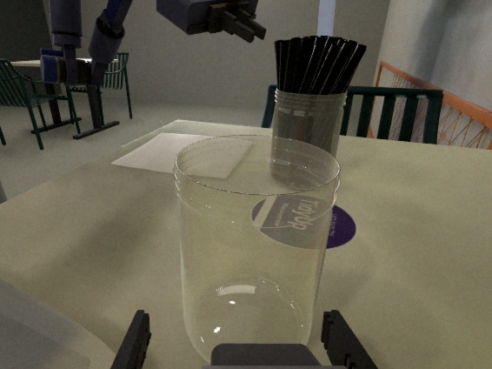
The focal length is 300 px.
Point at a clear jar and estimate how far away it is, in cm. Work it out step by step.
Location: (233, 280)
Endpoints: (180, 252), (327, 241)
Size in pixels = sqrt((327 - 180)^2 + (252 - 241)^2) = 147 px
Actual size: about 8.3 cm
Depth = focal length * actual size / size in pixels = 300 * 8.3 / 147 = 16.9 cm
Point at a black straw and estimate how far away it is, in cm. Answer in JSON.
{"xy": [306, 89], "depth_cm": 37.2}
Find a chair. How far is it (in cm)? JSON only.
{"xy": [431, 132], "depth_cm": 86.0}
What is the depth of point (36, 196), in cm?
41.9
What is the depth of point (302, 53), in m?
0.365
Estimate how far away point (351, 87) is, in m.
0.940
